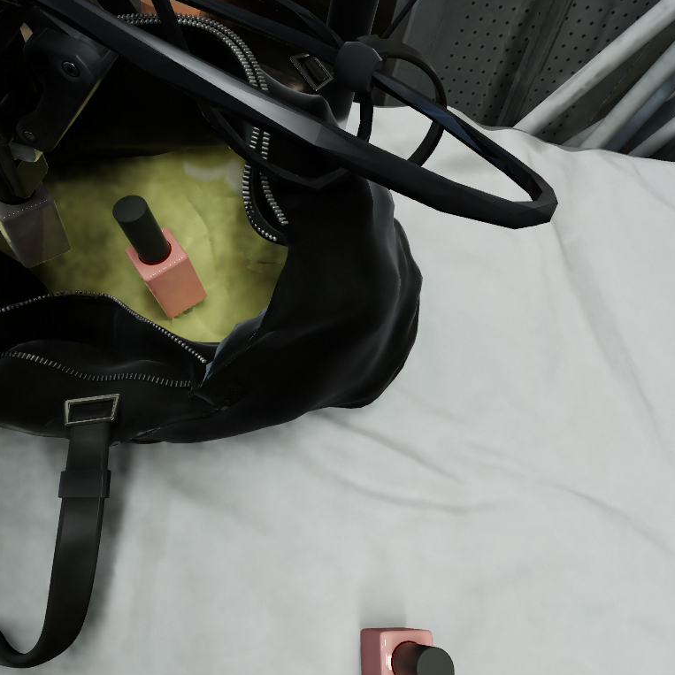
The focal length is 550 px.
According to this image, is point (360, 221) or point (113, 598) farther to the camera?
point (113, 598)

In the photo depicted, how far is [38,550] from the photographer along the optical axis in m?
0.29

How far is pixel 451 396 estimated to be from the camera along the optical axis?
1.247ft

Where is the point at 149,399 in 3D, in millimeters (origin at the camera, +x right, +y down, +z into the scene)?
(-84, 28, 246)

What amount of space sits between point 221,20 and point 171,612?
47.68 inches

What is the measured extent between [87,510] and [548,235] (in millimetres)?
399

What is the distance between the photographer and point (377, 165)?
9.4 cm

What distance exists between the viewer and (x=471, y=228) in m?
0.45

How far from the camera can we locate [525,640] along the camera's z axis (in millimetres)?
319

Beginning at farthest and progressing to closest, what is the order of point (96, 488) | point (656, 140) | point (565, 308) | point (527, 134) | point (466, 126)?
point (656, 140) → point (527, 134) → point (565, 308) → point (96, 488) → point (466, 126)

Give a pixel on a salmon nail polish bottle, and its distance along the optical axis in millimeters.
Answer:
(168,287), 307 millimeters

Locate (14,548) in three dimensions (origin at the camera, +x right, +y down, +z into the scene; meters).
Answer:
(-0.168, 0.110, 0.287)

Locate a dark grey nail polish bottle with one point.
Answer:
(28, 224)

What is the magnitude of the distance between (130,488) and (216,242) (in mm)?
159

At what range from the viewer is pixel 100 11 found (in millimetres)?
83

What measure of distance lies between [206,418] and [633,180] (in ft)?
1.52

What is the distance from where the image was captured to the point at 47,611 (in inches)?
8.06

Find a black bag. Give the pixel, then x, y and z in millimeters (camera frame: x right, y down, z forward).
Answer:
(334,256), at (-1, -33, 226)

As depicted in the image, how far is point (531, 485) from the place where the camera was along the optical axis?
0.36 meters

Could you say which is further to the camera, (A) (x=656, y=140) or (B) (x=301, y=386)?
(A) (x=656, y=140)
